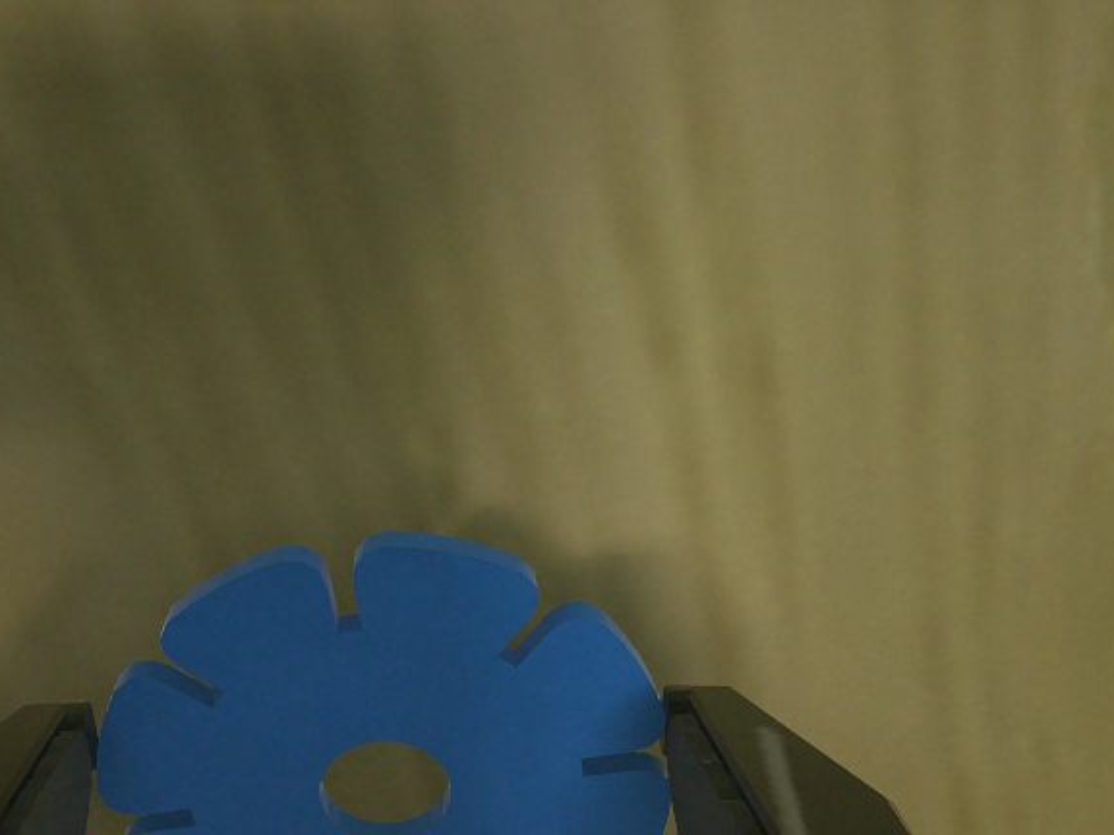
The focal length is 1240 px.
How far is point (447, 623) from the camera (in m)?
0.084
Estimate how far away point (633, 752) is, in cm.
9.1
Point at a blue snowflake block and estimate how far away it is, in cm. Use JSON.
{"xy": [227, 748], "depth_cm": 8.9}
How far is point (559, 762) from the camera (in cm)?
8.9
